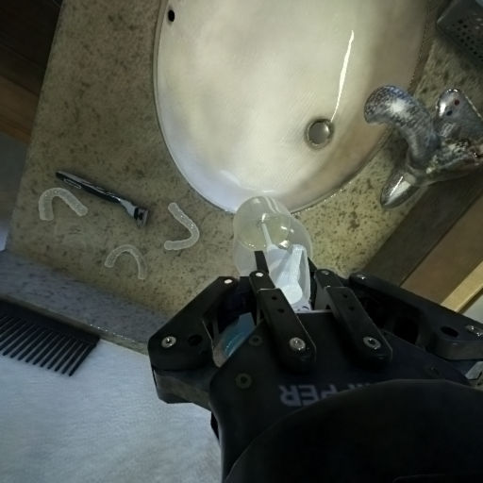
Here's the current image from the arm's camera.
Question: The distance from the gripper fingertips to the clear dental tray seen at (172, 207) is what in cm?
Answer: 21.8 cm.

Question: Is the gripper to the left of the faucet seen at (455, 155) in the image? Answer yes or no.
Answer: Yes.

Question: Distance from the jaw tips to the dental retainer seen at (141, 258) along the approach axis in cm?
Answer: 17.1 cm.

Question: Forward distance along the gripper's axis, fingertips to the black comb seen at (19, 315) in cm?
Answer: 8.4 cm.

Question: In the picture from the camera on the wrist, what's the up/down difference between the black comb seen at (19, 315) and the gripper's direction line in cm?
Answer: Down: 11.5 cm.

Question: How far forward must the end effector still travel before its fingertips draw level with the razor seen at (72, 179) in cm?
Answer: 16.5 cm.

Question: Say the move that gets the fingers lined up with the countertop organizer seen at (443, 22). In cm, please.
Answer: Right: 22.4 cm / up: 23.6 cm.

Question: Robot, how far forward along the gripper's pointing direction is the countertop organizer seen at (443, 22) from your fingertips in cm?
Answer: 17.6 cm.

